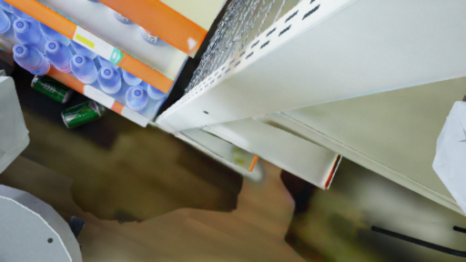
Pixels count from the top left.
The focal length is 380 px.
Tell me the along-axis distance from the gripper's tips to the surface at (271, 4). [centimetres] 42.4 cm
how much left or right till im lined up with the surface at (271, 4)
[centimetres] right by 3.2 cm
